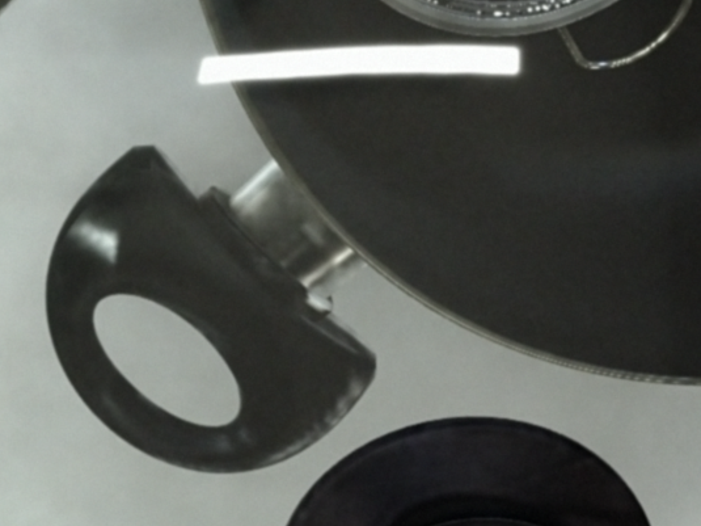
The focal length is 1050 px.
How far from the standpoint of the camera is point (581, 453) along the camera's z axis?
166 mm

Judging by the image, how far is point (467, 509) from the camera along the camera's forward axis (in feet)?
0.54

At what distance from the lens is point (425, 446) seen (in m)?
0.16

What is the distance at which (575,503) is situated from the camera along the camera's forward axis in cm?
16.7
